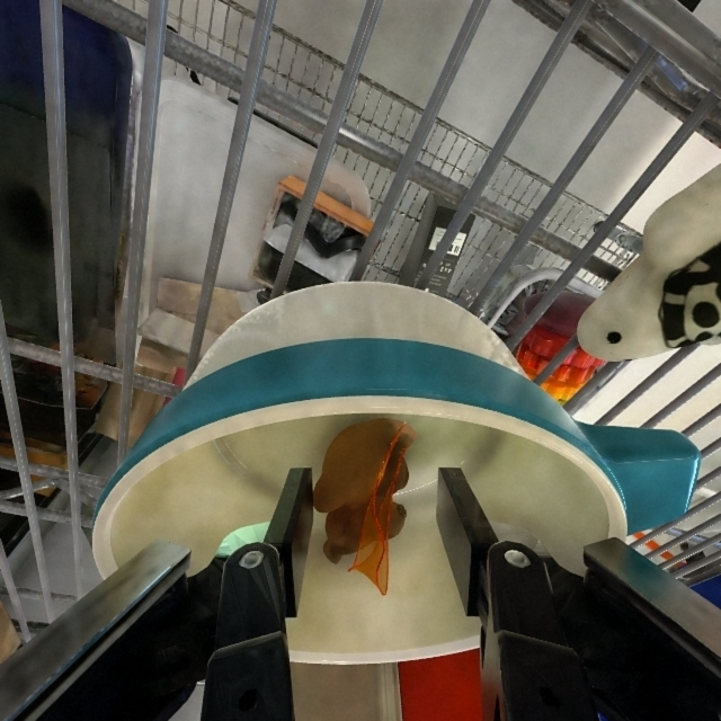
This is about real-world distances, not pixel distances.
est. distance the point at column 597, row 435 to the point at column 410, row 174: 7.7 centimeters
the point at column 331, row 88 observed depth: 64.0 centimeters
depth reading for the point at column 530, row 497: 11.9 centimeters
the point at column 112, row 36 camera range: 35.3 centimeters
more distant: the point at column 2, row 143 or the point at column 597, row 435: The point at column 2, row 143
